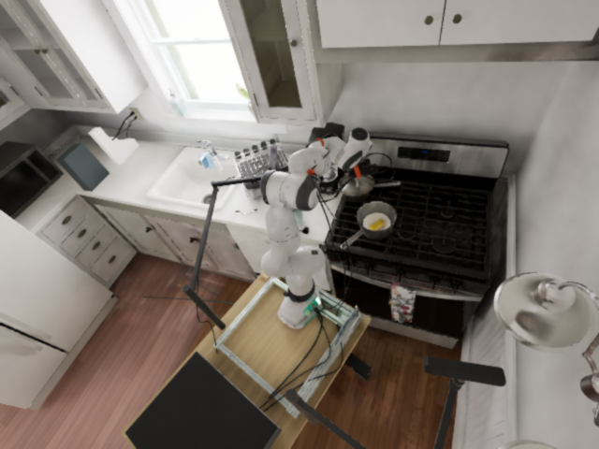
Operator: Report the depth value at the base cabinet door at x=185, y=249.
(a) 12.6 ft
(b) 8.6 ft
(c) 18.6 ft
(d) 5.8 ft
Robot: (b)
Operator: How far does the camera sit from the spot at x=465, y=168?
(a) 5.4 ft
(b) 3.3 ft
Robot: (a)
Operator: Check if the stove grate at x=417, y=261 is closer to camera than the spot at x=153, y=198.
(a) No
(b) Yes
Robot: (b)
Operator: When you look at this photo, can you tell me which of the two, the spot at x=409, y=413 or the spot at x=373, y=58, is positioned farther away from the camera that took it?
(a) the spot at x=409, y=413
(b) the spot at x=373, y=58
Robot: (a)
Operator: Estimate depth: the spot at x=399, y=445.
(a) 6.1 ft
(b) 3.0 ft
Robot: (a)
